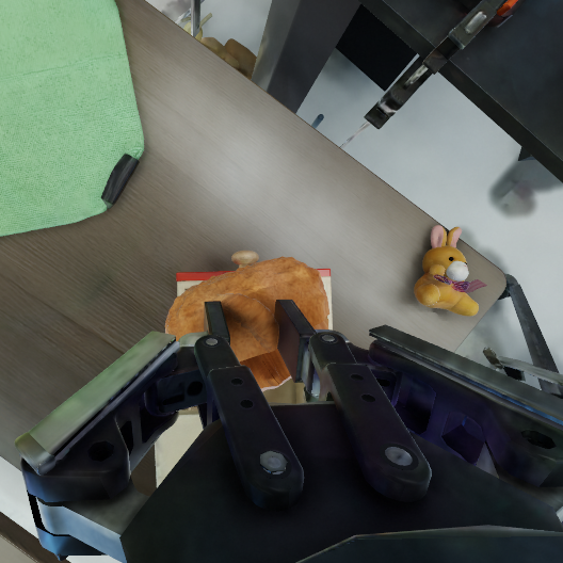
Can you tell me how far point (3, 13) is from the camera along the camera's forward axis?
0.988 ft

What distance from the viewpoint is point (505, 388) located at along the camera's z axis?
0.11m

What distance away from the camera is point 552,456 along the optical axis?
0.307 feet

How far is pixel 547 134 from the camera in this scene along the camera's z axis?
1.274ft

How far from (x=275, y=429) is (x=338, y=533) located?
0.02 m

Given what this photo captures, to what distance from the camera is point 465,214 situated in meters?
1.23

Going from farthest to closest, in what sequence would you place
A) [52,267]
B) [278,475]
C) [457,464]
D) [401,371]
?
[52,267], [401,371], [457,464], [278,475]

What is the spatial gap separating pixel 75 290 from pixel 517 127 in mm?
424

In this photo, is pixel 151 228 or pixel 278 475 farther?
pixel 151 228

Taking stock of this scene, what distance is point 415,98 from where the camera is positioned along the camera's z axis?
118.3cm

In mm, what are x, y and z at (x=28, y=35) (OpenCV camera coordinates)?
(-242, -234, 307)

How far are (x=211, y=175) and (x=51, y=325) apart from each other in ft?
0.71

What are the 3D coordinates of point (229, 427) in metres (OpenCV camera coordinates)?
(-0.013, 0.033, 0.081)

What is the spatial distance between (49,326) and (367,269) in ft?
1.04

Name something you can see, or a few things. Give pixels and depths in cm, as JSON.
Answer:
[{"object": "orange plush toy", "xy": [445, 294], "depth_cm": 37.3}, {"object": "green cloth", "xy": [39, 52], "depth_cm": 30.9}]

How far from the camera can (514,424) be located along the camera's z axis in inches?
4.01

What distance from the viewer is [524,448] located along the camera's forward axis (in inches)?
3.74

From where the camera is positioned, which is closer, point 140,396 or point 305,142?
point 140,396
